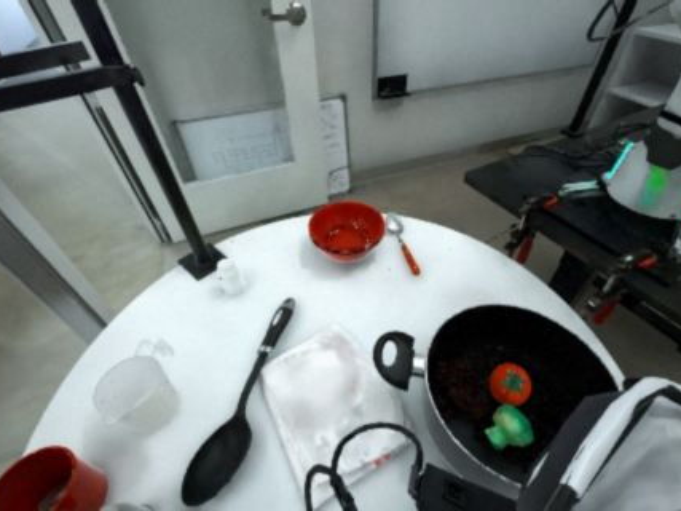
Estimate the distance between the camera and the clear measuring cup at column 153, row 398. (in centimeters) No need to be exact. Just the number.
46
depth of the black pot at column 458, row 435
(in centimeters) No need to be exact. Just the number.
47
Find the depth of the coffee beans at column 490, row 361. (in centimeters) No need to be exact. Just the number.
53
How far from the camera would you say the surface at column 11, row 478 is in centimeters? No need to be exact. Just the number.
41
